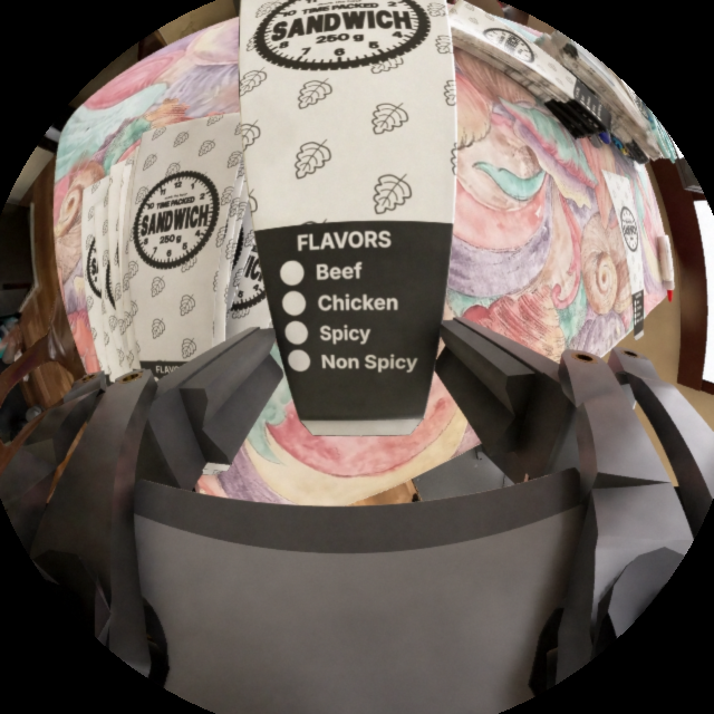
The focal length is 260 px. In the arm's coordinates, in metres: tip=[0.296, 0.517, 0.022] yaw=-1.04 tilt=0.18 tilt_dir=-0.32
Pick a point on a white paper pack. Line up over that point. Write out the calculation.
White paper pack: pixel (218, 325)
Going straight down, the gripper lands at: (340, 323)
Offset right in the image: about -0.091 m
Offset up in the image: about 0.009 m
Image right, in the arm's axes = (cos(yaw), sin(yaw)) = (cos(-1.04), sin(-1.04)) = (0.506, -0.862)
Image up, in the arm's axes = (-sin(yaw), cos(yaw)) = (0.862, 0.506)
Move = offset right * image right + offset up * image up = -0.091 * (0.506, -0.862) + 0.009 * (0.862, 0.506) = (-0.038, 0.083) m
New position = tip + move = (0.296, 0.517) + (-0.038, 0.083) = (0.258, 0.600) m
Distance to move = sqrt((-0.038)^2 + 0.083^2) = 0.091 m
Lined up already (within 0.02 m)? 0.091 >= 0.02, so no
